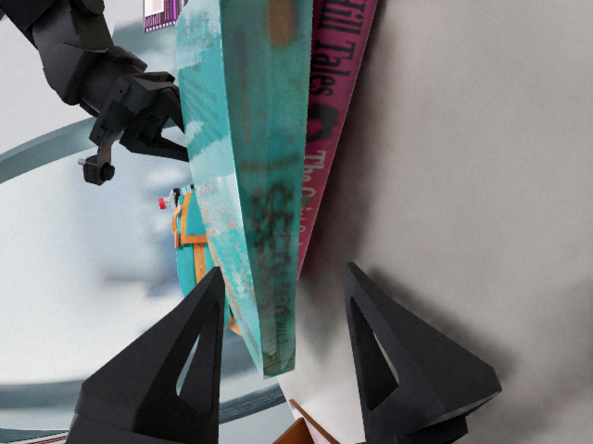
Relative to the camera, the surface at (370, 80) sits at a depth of 8.7 cm.
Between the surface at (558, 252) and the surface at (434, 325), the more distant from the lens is the surface at (434, 325).
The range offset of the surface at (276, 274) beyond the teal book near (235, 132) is 4.3 cm.
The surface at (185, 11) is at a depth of 9.3 cm.
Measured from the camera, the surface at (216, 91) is 7.0 cm away.
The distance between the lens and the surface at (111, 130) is 19.4 cm.
